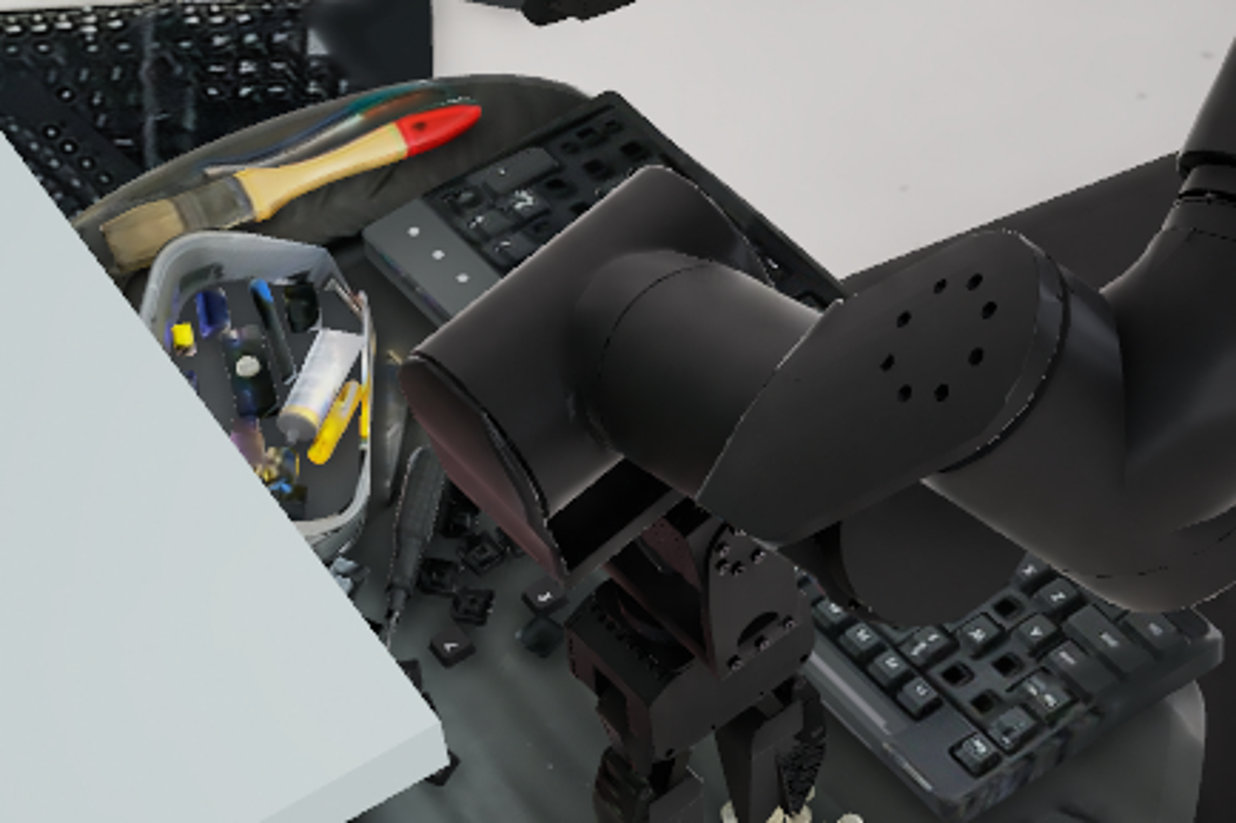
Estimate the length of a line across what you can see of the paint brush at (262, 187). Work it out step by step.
Actual size ≈ 19.0 cm
Edges: (108, 250), (478, 100)
Size in the image = √((478 - 108)² + (250 - 100)²) = 399 px
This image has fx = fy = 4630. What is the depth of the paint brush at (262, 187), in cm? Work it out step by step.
Depth = focal length · actual size / size in the image = 4630 · 19.0 / 399 = 220.5 cm
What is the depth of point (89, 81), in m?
2.824
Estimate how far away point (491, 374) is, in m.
1.583
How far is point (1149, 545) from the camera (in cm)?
139.3
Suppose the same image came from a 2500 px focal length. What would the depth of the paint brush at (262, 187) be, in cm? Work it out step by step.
Depth = focal length · actual size / size in the image = 2500 · 19.0 / 399 = 119.0 cm
